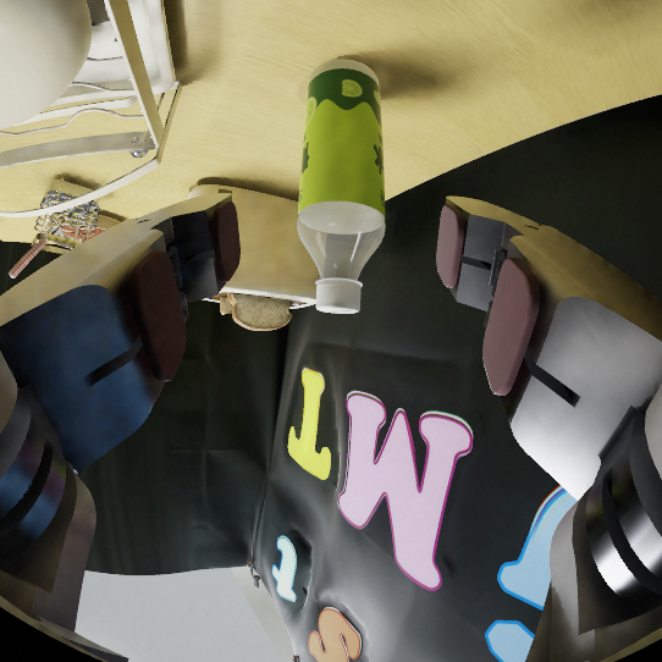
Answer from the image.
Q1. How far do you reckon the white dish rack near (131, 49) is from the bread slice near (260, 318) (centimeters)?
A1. 39 centimetres.

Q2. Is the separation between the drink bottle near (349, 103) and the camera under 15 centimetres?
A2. No.

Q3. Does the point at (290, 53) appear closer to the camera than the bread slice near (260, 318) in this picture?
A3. Yes.

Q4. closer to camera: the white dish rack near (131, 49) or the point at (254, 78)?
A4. The white dish rack near (131, 49).

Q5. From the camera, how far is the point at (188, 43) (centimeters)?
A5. 19 centimetres.

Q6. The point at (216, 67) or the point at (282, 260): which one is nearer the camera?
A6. The point at (216, 67).

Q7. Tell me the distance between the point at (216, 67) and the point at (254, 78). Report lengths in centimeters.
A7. 4 centimetres.

